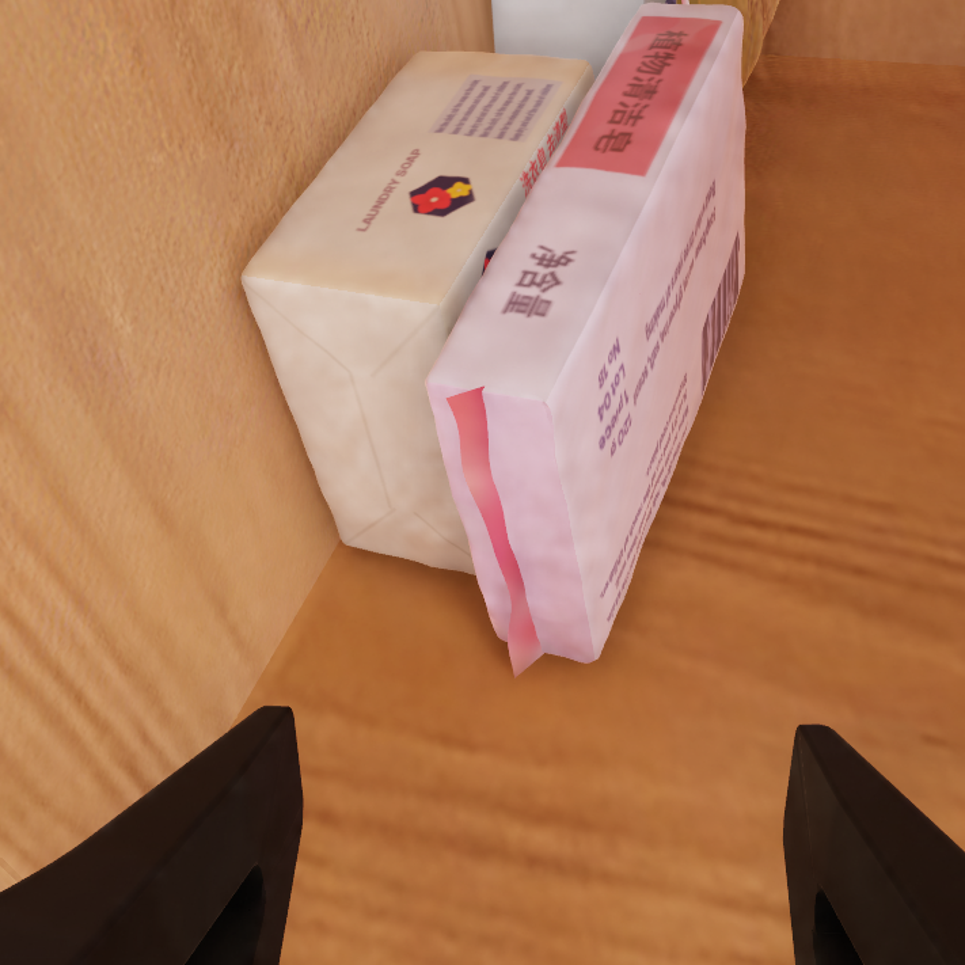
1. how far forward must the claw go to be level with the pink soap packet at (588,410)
75 mm.
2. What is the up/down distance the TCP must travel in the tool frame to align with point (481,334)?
Up by 14 mm.
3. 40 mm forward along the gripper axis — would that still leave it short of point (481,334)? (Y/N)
Y.
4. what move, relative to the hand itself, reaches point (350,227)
Left by 34 mm, up by 22 mm and forward by 99 mm.
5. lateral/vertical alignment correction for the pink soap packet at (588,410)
Right by 4 mm and up by 1 mm.
